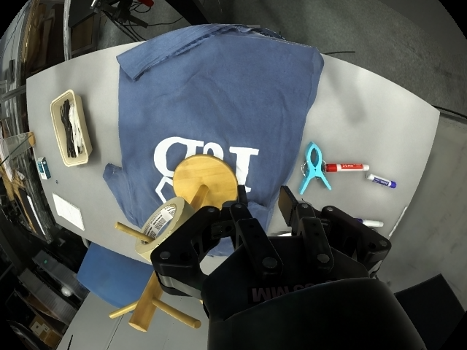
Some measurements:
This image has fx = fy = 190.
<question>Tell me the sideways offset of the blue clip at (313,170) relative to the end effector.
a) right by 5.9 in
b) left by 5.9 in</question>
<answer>a)</answer>
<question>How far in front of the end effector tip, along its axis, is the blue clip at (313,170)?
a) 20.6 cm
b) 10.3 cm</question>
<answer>a)</answer>
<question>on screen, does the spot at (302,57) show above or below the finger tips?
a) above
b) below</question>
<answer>a)</answer>
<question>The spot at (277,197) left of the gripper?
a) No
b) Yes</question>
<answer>a)</answer>
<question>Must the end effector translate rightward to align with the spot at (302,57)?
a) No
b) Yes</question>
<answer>b)</answer>
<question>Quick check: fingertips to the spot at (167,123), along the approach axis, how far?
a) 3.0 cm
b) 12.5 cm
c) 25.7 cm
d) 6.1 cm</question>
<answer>c)</answer>
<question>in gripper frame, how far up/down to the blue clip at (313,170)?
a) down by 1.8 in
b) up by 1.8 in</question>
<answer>a)</answer>
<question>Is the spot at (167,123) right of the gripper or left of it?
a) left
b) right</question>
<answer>a)</answer>
